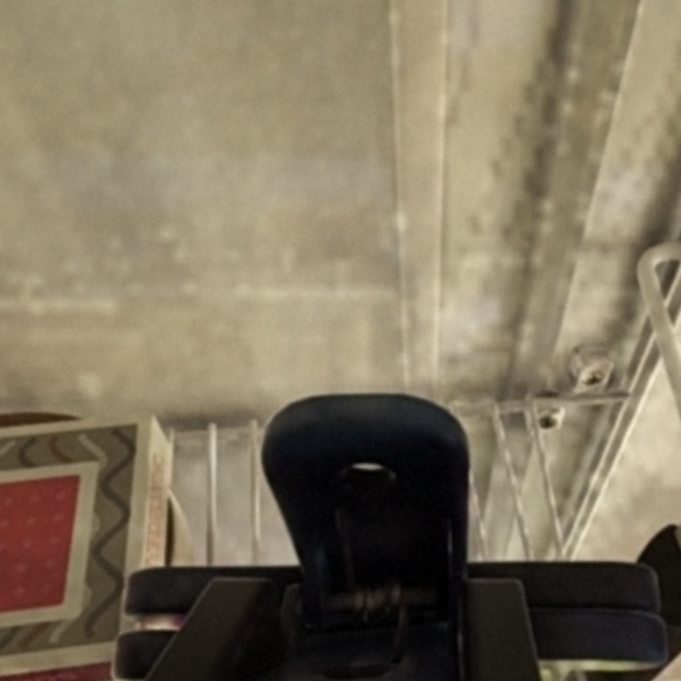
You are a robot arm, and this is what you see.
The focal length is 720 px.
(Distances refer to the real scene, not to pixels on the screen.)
The spot at pixel (72, 130) and the spot at pixel (210, 386) are 3.5 inches apart.
The z-distance from the camera to the spot at pixel (676, 510) is 12.6 inches.
In the real scene, the spot at pixel (217, 104) and the spot at pixel (676, 510) are separated by 10.8 inches, point to point.
The spot at pixel (406, 444) sits 3.0 inches from the camera.
The spot at pixel (301, 165) appears at a camera distance of 6.9 inches.
